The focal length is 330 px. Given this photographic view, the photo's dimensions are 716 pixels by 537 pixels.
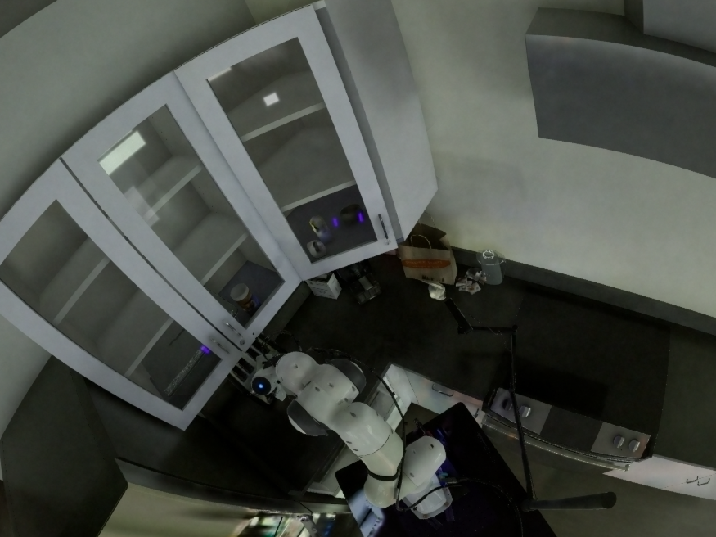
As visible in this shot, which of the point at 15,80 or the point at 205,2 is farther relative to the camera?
the point at 205,2

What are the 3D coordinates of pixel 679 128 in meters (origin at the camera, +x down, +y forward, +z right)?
(-0.269, 0.390, 0.648)

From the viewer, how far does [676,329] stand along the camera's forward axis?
3.312 feet

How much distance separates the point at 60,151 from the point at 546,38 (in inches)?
50.73

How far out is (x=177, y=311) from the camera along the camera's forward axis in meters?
0.852

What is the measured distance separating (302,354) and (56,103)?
3.569 ft

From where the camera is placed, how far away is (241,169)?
887mm

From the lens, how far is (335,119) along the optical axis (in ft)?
2.758

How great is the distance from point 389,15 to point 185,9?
76.0cm

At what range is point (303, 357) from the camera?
80.4 centimetres

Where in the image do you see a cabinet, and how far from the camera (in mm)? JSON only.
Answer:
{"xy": [43, 250], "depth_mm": 507}

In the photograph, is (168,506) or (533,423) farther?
(533,423)

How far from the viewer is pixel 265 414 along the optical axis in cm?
141.8

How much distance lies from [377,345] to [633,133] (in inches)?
51.21

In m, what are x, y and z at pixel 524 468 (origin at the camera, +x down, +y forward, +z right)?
(0.696, 0.905, 0.590)

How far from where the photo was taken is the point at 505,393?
1174mm

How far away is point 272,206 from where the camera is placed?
1.001 m

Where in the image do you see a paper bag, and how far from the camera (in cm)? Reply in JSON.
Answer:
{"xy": [432, 264], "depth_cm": 148.4}

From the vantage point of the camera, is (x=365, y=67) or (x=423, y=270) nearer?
(x=365, y=67)
